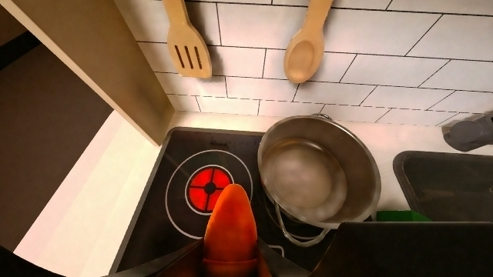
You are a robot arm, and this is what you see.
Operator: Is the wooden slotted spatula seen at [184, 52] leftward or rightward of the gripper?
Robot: Left.
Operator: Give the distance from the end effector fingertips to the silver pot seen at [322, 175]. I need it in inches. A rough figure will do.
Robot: Around 6 inches.
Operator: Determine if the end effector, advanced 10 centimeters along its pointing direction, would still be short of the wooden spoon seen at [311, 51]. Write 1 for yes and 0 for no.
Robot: 0
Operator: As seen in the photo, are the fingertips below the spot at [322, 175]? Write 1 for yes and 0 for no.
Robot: 1.
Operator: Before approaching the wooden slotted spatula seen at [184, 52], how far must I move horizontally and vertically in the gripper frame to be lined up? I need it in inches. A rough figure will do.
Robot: Left 2 inches, then up 6 inches.
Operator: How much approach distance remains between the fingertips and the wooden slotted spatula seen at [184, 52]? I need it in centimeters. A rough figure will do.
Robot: Around 9 centimeters.
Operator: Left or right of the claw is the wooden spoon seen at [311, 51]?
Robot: Right.
